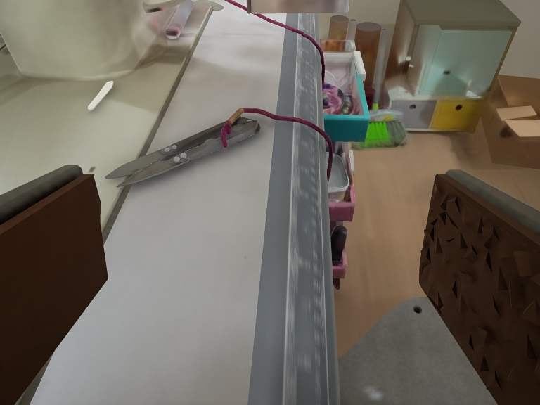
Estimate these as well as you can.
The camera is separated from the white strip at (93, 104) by 29.3 cm.
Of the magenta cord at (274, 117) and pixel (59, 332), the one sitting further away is the magenta cord at (274, 117).
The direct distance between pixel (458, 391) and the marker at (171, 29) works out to 52.5 cm.
